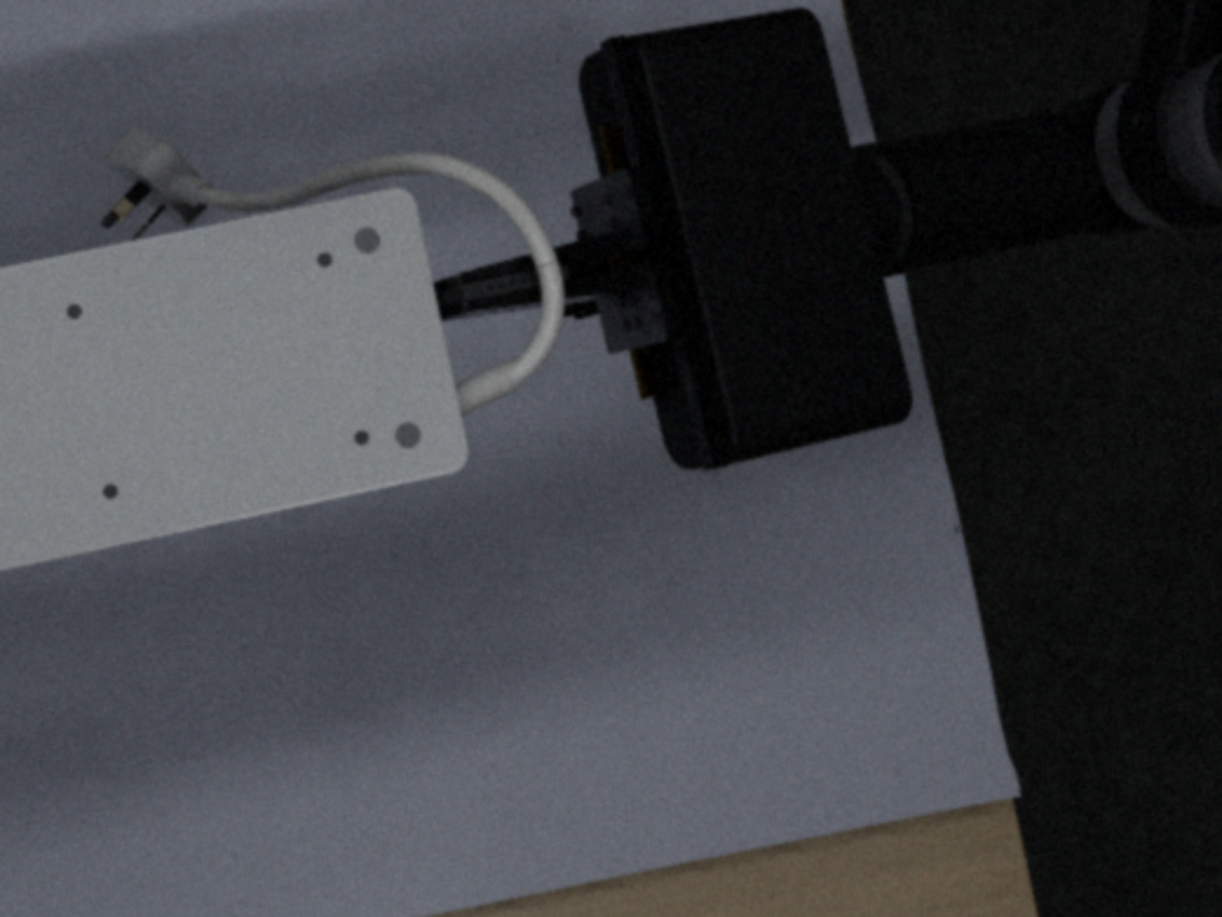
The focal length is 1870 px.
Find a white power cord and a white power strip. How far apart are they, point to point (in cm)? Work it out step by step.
White power cord: pixel (179, 181), depth ≈ 72.4 cm
White power strip: pixel (137, 352), depth ≈ 57.3 cm
Difference in the image plane ≈ 6.1 cm
Depth difference = 72.4 − 57.3 = 15.1 cm
Total distance = √(difference in the image plane² + depth difference²) = √(6.1² + 15.1²) = 16.3 cm
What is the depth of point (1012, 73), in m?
1.531
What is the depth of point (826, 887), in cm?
85.2
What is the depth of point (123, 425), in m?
0.572
